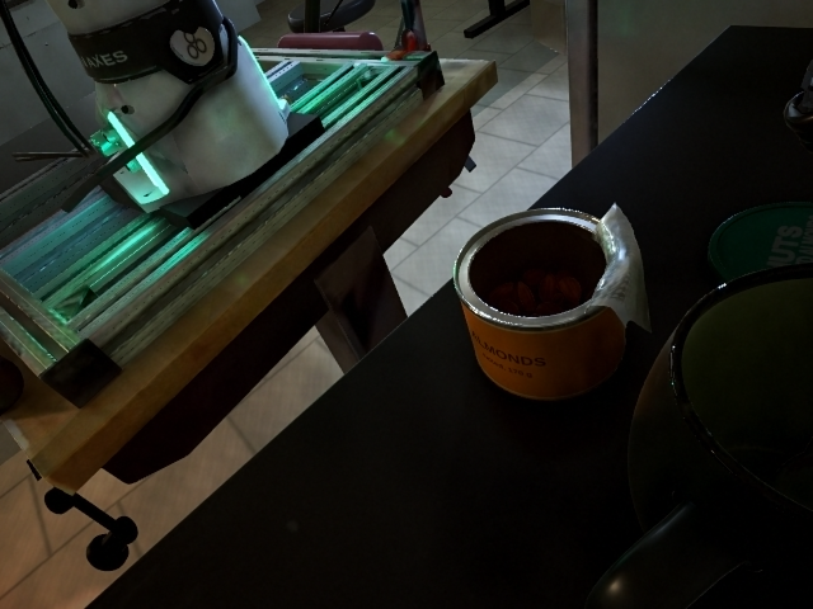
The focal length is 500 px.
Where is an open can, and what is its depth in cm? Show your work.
Position in the image: (567, 241)
Edge pixels: (530, 210), (585, 395)
Size in pixels = sqrt((585 - 530)**2 + (395 - 210)**2) = 193 px
Real size ~ 10.4 cm
Distance = focal length * real size / size in pixels = 500 * 10.4 / 193 = 26.9 cm
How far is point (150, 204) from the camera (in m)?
0.458
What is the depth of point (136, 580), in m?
0.261
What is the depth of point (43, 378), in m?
0.355
